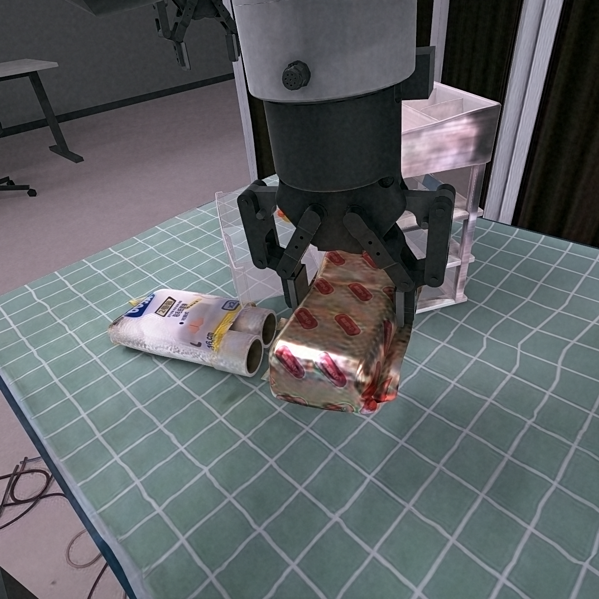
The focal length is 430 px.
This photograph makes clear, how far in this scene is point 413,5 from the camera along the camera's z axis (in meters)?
0.194

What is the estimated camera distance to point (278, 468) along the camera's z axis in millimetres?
395

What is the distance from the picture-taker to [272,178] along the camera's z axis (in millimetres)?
973

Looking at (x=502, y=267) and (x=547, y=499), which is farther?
(x=502, y=267)

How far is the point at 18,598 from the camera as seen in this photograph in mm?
347

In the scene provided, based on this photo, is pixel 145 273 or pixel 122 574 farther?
pixel 145 273

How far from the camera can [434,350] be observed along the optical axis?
19.62 inches

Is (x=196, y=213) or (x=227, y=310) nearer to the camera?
(x=227, y=310)

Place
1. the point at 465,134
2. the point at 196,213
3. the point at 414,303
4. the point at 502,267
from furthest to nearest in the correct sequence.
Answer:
the point at 196,213
the point at 502,267
the point at 465,134
the point at 414,303

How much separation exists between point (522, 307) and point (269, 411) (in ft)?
1.136

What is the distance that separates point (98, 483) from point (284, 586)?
0.199m

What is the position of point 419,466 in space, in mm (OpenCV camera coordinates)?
(107, 149, 384)

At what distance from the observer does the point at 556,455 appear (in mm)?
380

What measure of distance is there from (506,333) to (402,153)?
0.251m

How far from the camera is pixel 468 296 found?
572mm

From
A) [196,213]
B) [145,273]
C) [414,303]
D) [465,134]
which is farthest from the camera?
[196,213]

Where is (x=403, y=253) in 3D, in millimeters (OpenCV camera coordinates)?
(70, -31, 289)

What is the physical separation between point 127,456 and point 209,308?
18.3 cm

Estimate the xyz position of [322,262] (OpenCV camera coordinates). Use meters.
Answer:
(0.019, -0.031, 0.358)

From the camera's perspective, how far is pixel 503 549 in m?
0.324

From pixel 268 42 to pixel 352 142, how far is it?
59 mm

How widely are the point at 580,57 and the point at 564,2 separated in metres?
0.079

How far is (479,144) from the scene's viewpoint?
43.4 cm
